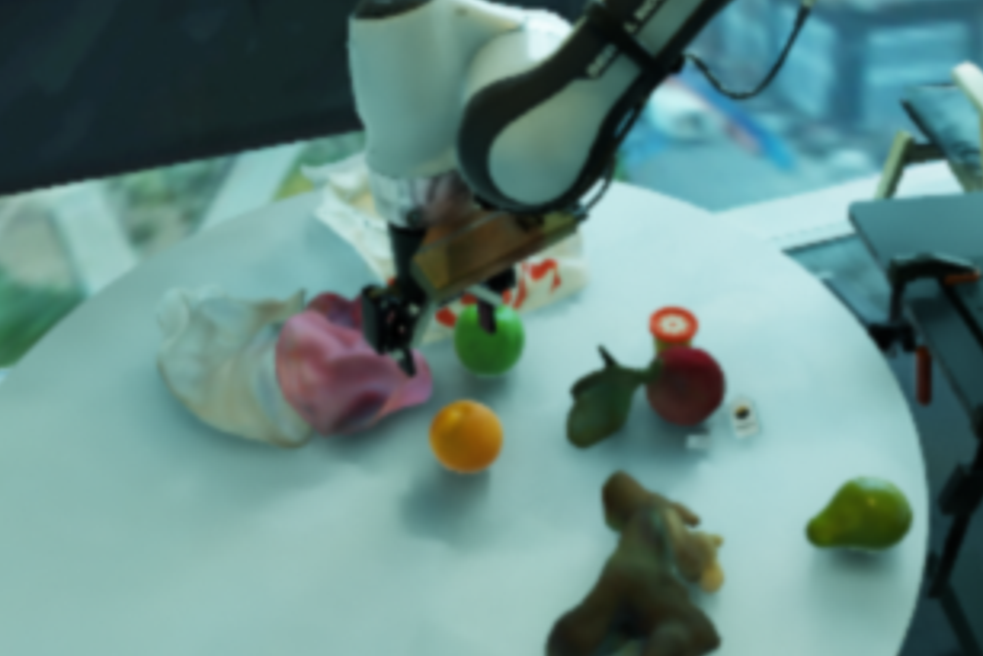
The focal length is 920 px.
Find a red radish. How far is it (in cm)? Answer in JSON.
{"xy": [683, 382], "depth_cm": 90.4}
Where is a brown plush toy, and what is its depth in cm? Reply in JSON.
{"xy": [590, 648], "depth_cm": 72.7}
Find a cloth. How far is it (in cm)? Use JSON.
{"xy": [228, 382], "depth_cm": 96.8}
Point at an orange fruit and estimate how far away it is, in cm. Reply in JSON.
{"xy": [469, 433], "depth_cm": 87.5}
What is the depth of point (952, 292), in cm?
98.0
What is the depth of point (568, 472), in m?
0.905
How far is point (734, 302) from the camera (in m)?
1.083
